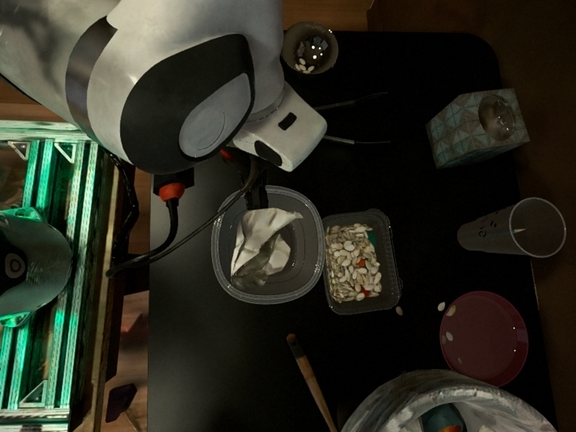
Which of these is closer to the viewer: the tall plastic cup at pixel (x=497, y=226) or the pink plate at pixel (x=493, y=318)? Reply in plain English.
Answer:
Comparing how far the tall plastic cup at pixel (x=497, y=226) and the pink plate at pixel (x=493, y=318) are from the camera, the nearer is the tall plastic cup.
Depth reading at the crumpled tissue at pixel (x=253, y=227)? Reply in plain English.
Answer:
From where the picture was taken, the crumpled tissue at pixel (x=253, y=227) is about 0.521 meters away.
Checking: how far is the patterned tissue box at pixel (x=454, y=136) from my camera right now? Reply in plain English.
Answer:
The scene depth at the patterned tissue box at pixel (x=454, y=136) is 0.621 meters.
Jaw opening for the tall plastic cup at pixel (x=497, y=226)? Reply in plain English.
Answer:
The physical width of the tall plastic cup at pixel (x=497, y=226) comes out to 0.089 meters.
